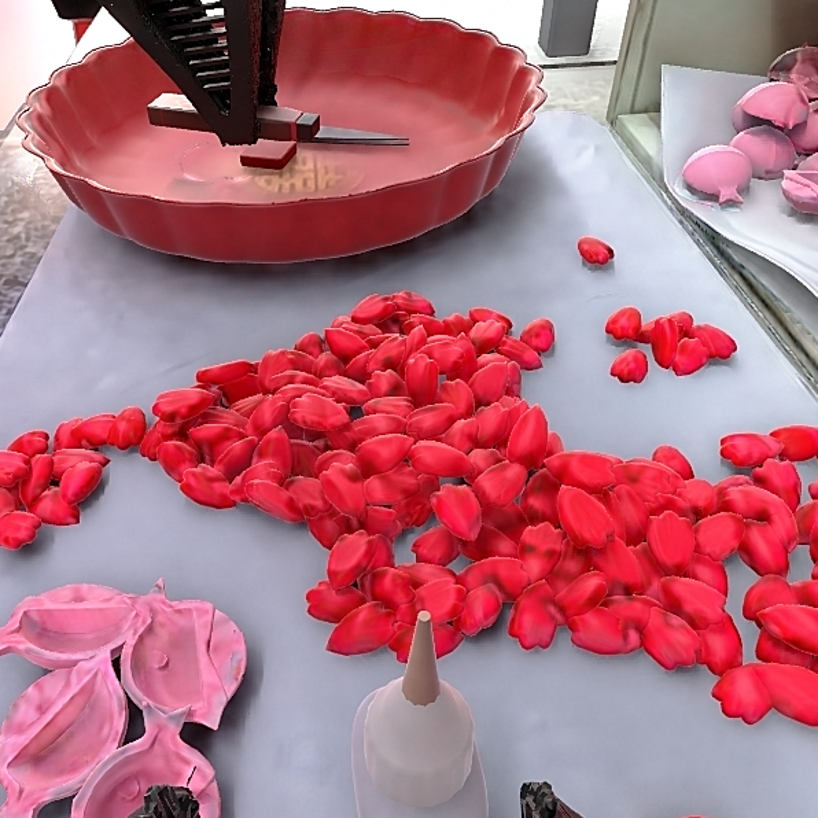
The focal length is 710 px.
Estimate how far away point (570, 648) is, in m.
0.191
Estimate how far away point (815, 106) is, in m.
0.341
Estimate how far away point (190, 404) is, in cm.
23.2
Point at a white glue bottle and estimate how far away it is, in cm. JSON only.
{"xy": [413, 747], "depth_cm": 10.9}
